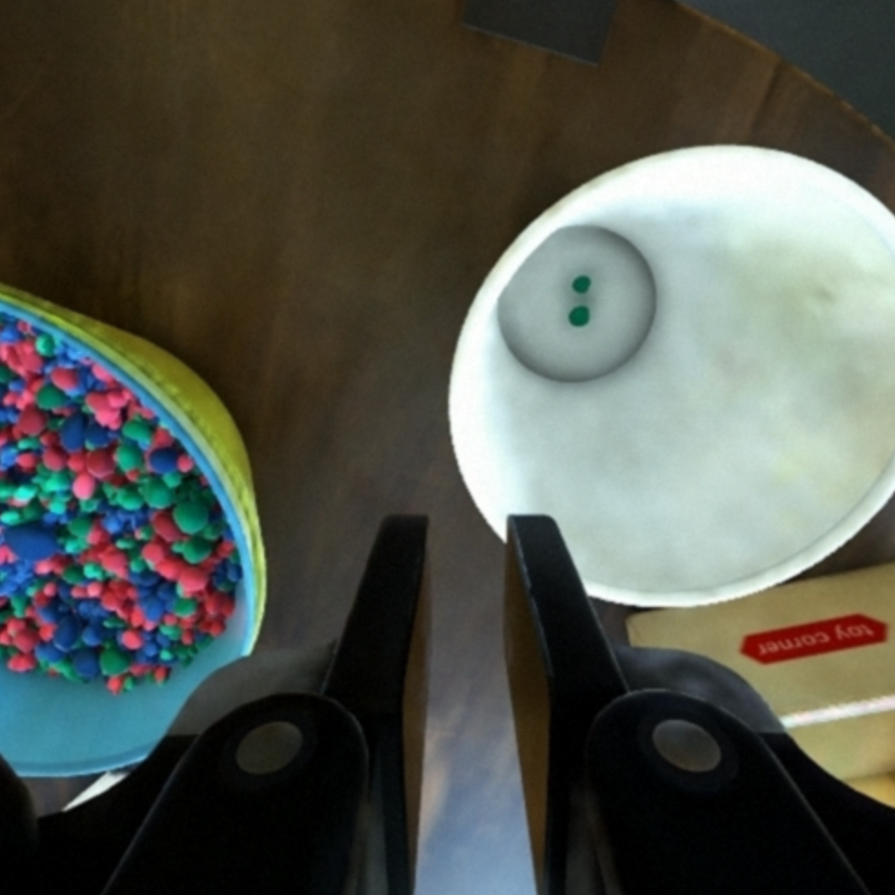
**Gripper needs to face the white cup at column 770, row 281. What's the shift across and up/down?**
The offset is 2.9in to the right and 1.7in up.

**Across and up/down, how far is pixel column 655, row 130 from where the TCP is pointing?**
Approximately 2.6in to the right and 3.8in up.

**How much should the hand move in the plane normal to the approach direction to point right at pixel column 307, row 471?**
The sideways and vertical offset from the gripper's axis to pixel column 307, row 471 is 2.6in to the left and 1.3in down.

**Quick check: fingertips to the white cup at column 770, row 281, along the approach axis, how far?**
Around 2.3in to go.

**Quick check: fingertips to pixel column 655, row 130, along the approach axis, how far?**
Looks like 4.9in.

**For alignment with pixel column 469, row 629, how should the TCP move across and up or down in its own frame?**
0.2in to the right and 4.6in down.

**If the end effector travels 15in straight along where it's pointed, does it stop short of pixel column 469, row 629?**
no

